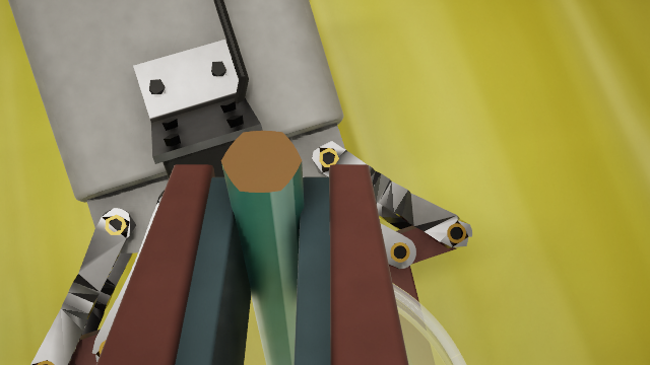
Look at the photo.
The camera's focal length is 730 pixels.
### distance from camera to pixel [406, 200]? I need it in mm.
221 millimeters

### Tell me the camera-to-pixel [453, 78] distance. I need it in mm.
369 millimeters

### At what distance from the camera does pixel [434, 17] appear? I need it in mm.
384 millimeters

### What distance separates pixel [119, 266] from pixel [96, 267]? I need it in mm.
27 millimeters

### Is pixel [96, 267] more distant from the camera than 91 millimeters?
yes

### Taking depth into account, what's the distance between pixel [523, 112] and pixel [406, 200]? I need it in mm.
163 millimeters

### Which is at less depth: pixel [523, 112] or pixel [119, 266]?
pixel [119, 266]

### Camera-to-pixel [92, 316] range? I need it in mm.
236 millimeters

